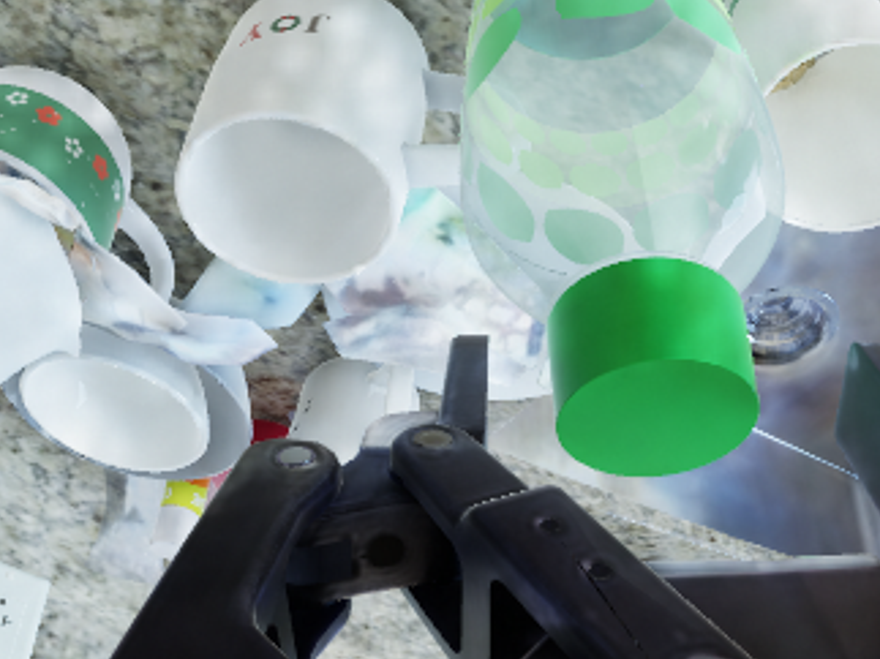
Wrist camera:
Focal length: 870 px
In the camera picture, the vertical way to aim at the green bottle at pixel [603, 170] is up.
To line the gripper up with the spot at [706, 23], it should move 1.7 centimetres right and 6.4 centimetres up.
Seen from the camera, the green bottle at pixel [603, 170] lies at a depth of 17.9 centimetres.
